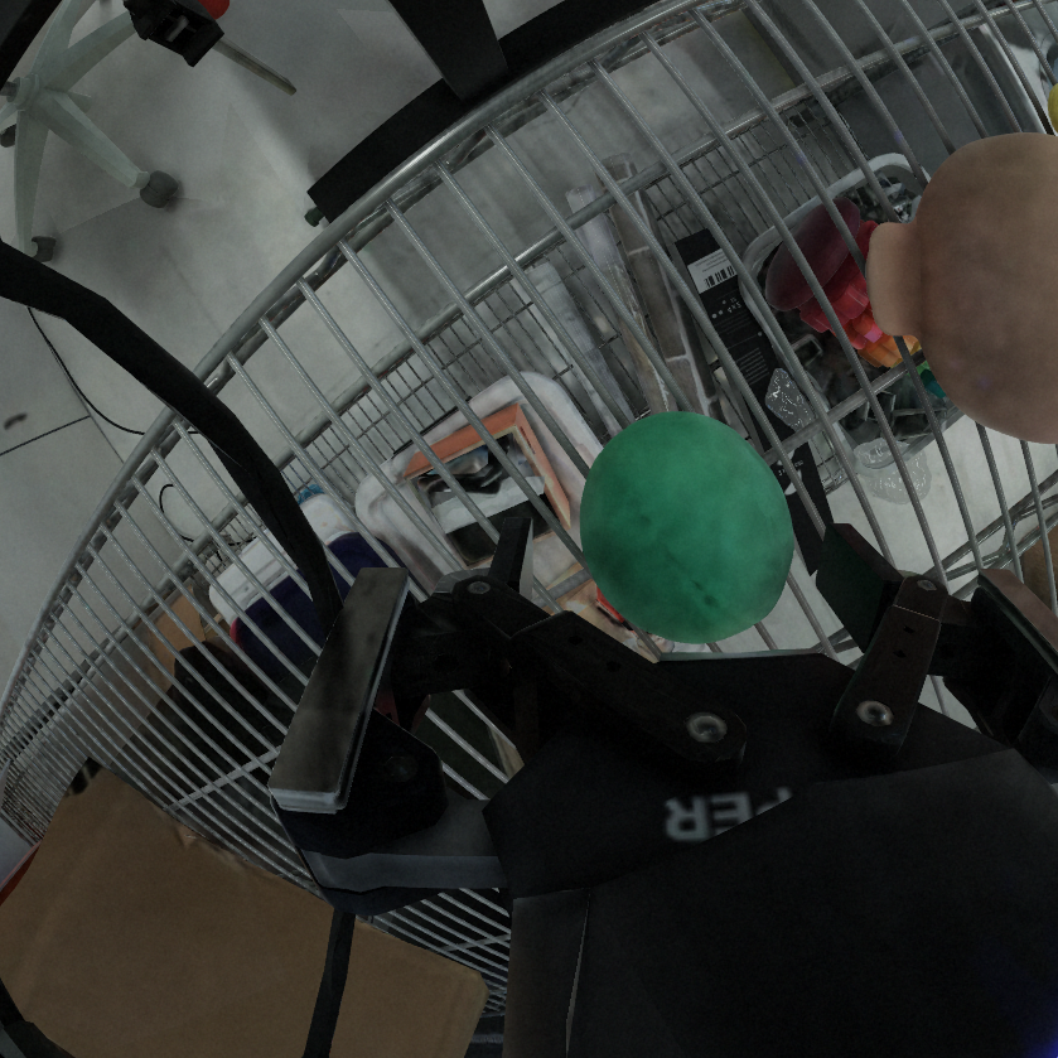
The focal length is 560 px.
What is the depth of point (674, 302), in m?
0.668
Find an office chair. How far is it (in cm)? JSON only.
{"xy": [81, 135], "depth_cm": 52.8}
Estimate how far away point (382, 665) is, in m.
0.083
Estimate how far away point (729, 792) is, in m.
0.066
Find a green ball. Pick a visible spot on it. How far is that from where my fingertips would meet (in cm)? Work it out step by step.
Where the fingertips would meet: pixel (676, 533), depth ≈ 17.0 cm
Green ball: pixel (657, 559), depth ≈ 14.2 cm
Forward = object depth - fingertip depth = 14.2 - 17.0 = -2.8 cm
Right of the fingertips ≈ -0.9 cm
Down from the fingertips ≈ 0.5 cm
Distance = √(forward² + right² + down²) = √((-2.8)² + (-0.9)² + 0.5²) = 3.0 cm
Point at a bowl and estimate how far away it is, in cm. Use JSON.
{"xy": [980, 284], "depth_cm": 13.3}
